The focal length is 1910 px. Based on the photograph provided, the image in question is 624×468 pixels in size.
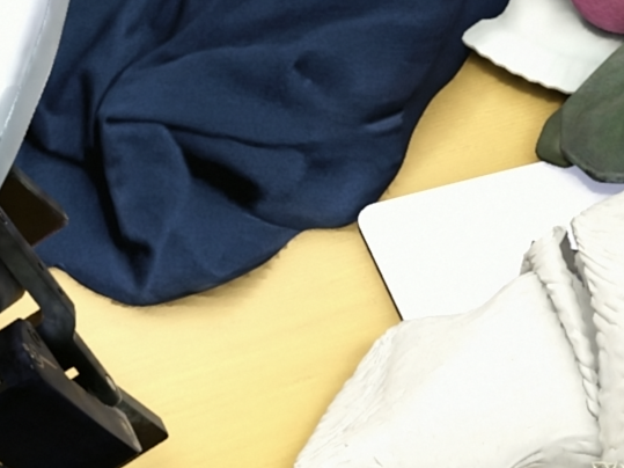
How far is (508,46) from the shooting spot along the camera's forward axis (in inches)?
33.41

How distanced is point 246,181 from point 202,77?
0.046 metres

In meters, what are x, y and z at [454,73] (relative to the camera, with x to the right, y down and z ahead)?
(0.063, -0.071, 0.852)

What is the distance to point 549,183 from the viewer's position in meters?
0.815

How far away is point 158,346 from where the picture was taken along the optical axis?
758 mm

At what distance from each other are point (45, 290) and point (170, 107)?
0.894 feet

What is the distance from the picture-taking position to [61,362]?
20.56 inches

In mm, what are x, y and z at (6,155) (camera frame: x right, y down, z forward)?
(-63, -16, 390)

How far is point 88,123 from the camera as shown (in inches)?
31.29

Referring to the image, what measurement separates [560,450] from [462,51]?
22.5cm

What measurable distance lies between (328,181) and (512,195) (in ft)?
0.261

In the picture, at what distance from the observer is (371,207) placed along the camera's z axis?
2.627 ft

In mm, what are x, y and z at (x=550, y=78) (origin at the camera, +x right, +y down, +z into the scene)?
(103, -67, 838)

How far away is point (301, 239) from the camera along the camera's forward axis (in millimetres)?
795

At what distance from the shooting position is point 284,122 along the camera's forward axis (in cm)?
78.3

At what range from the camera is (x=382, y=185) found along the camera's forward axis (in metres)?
0.807
